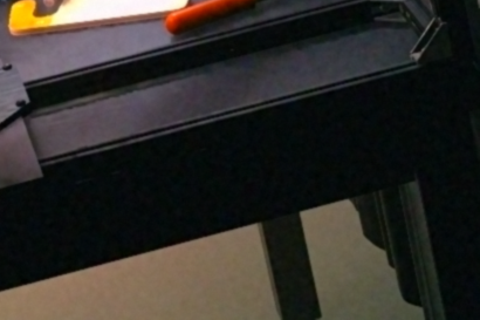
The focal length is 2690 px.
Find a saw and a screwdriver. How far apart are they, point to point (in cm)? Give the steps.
Saw: pixel (20, 22), depth ≈ 238.8 cm
Screwdriver: pixel (187, 16), depth ≈ 227.9 cm
Gap across the image ≈ 14.3 cm
Depth gap = 238.8 − 227.9 = 10.9 cm
Total distance = √(gap across the image² + depth gap²) = √(14.3² + 10.9²) = 18.0 cm
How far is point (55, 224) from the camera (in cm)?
210.1
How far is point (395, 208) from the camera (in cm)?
277.7
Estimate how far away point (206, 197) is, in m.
2.110
